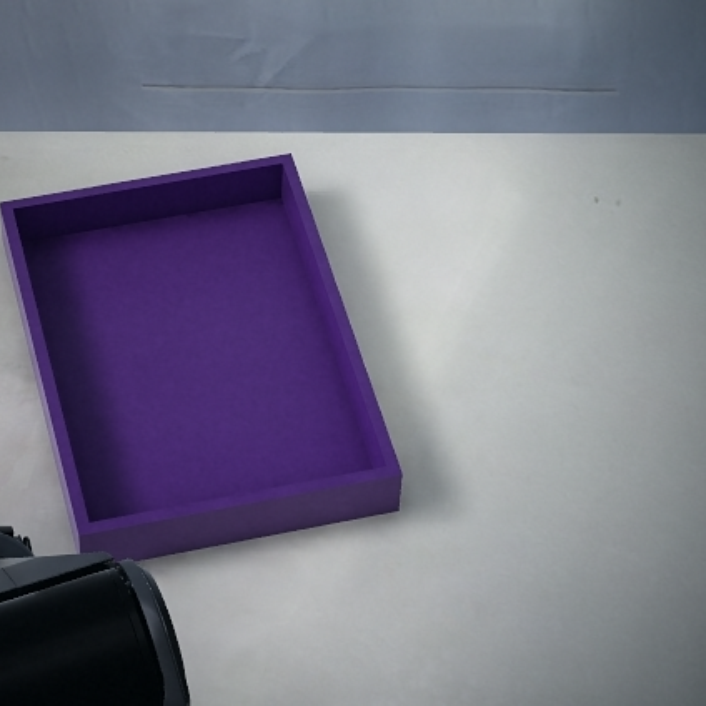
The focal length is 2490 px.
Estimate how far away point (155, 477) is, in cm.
156.7
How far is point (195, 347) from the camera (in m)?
1.635
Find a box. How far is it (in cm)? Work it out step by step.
Pixel: (162, 345)
Opposite edges: (39, 394), (349, 321)
Size in pixels = √((349 − 39)² + (394 − 321)²) = 318 px
True size ≈ 20.5 cm
Distance from the camera = focal length × true size ÷ size in pixels = 2490 × 20.5 ÷ 318 = 160.5 cm
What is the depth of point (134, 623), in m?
0.941
